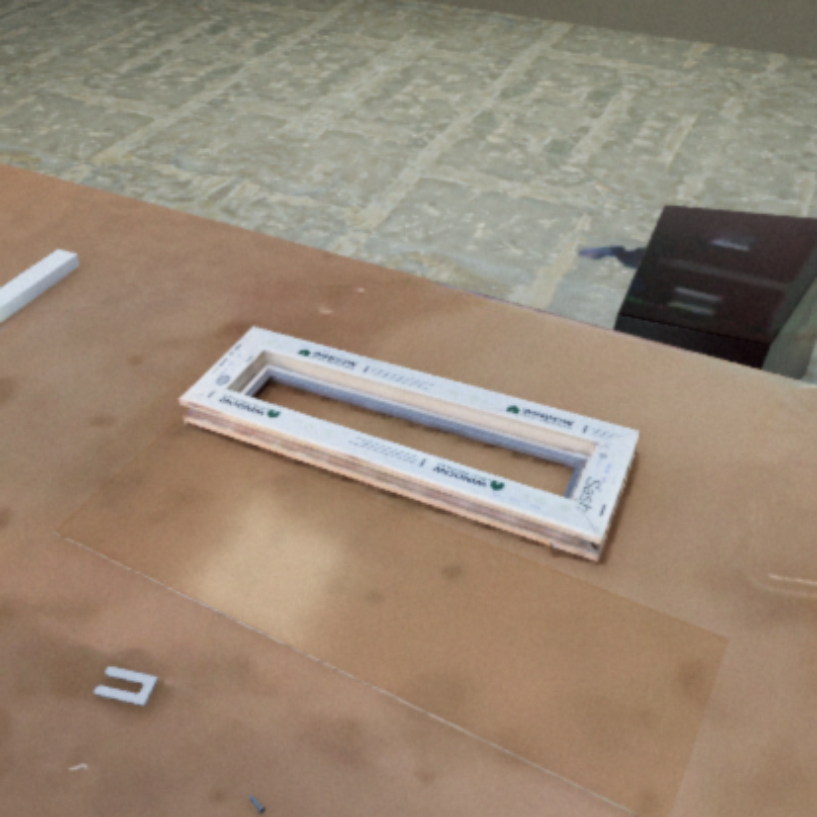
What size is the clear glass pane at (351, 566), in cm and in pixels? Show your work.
True size: about 65.1 cm
Endpoints: (132, 460), (696, 734)
Size in pixels = sqrt((696 - 132)^2 + (734 - 460)^2) = 627 px
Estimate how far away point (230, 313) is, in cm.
127.0
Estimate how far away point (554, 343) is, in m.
1.21
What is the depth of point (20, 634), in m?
0.87
